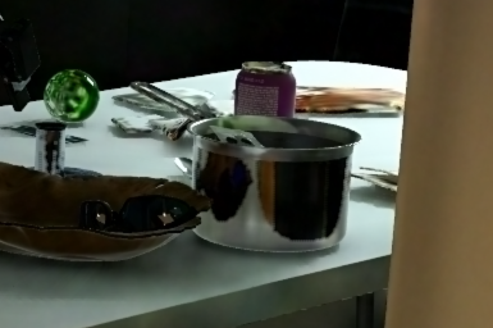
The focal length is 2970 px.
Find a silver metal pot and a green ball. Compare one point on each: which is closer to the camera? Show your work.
Silver metal pot: at (273, 205), depth ≈ 286.0 cm
Green ball: at (77, 91), depth ≈ 344.8 cm
Comparison: 286.0 < 344.8
Answer: silver metal pot
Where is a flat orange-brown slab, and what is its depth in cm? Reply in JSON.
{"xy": [306, 94], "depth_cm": 366.3}
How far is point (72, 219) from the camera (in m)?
2.888
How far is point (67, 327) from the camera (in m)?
2.548
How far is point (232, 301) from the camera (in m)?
2.715
